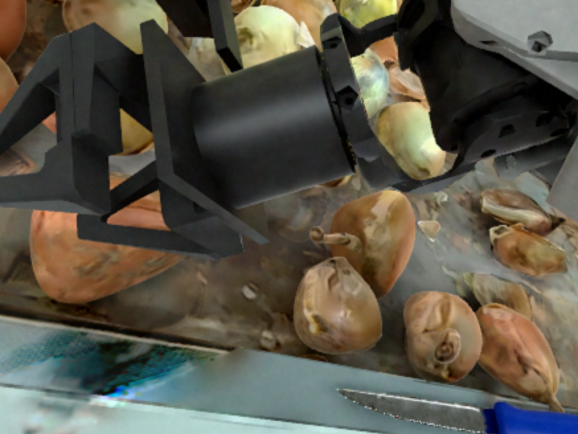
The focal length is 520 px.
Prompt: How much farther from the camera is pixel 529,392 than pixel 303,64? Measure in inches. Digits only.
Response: 9.6

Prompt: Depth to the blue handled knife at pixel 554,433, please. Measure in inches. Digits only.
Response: 15.6

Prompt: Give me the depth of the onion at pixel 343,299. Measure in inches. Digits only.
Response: 15.7

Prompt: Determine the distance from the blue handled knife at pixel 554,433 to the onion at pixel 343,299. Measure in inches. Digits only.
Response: 7.5

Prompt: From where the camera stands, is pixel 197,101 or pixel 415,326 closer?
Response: pixel 197,101

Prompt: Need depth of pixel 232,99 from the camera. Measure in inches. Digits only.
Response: 8.0

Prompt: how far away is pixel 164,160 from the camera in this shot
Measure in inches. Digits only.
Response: 7.0

